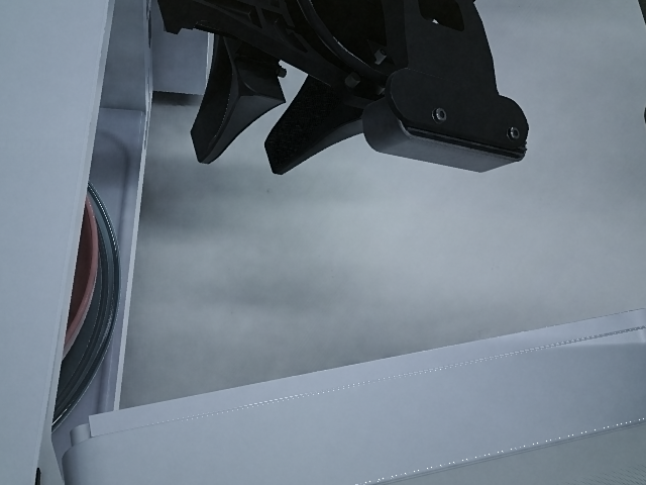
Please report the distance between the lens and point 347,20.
38.1 centimetres

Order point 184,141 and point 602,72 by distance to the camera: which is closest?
point 184,141

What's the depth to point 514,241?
59.3 centimetres

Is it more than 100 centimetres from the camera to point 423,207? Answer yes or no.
no

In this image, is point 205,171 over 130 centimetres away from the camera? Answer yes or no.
no

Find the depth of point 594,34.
71.8 centimetres

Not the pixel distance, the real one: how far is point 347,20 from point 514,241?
25.8 centimetres

